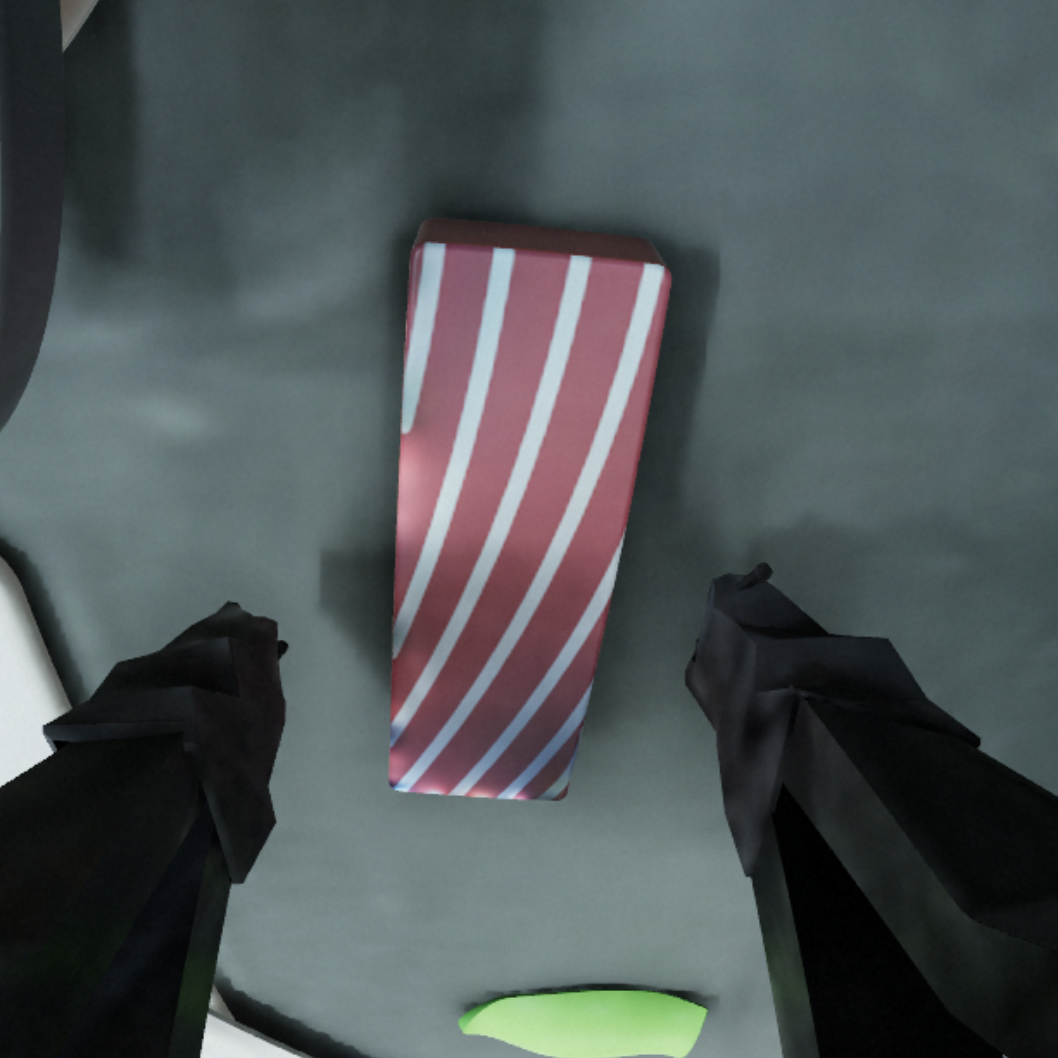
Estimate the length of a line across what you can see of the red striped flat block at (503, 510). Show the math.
Actual size ≈ 2.5 cm
Endpoints: (397, 502), (626, 521)
Size in the image = √((626 − 397)² + (521 − 502)²) = 230 px
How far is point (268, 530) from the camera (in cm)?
11.0
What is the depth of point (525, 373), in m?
0.09
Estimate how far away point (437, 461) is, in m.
0.09
